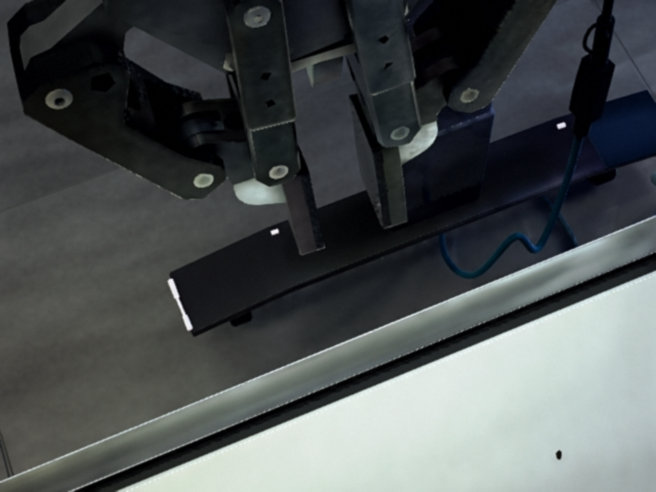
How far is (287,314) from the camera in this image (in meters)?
1.457

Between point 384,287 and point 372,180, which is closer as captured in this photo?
point 372,180

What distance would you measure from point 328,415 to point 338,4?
0.267 meters

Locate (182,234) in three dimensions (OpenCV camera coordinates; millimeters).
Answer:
(-184, -15, 1513)

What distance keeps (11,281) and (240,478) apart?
3.520 ft

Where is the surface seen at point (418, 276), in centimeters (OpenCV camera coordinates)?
(11.2, 3.7, 147.0)

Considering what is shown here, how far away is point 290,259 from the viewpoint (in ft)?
4.348

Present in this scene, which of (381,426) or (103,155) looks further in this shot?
(381,426)

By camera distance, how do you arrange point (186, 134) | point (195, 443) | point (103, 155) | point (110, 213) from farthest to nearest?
point (110, 213), point (195, 443), point (186, 134), point (103, 155)

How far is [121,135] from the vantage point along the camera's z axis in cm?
27.0

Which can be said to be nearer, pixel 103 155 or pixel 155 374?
pixel 103 155

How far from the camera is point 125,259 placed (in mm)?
1501

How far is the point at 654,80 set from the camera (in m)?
1.572

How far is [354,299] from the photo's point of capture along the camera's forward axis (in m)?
1.461

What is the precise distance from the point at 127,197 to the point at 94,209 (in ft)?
0.147

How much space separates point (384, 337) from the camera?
0.568 metres

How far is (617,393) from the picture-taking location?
0.495m

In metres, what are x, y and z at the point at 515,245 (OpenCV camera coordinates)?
(0.232, -0.001, 1.480)

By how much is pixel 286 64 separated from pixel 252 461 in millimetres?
263

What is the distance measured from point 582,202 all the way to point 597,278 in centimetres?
94.5

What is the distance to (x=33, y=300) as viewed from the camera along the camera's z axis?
1484 mm

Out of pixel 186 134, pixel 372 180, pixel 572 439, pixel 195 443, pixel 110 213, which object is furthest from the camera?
pixel 110 213
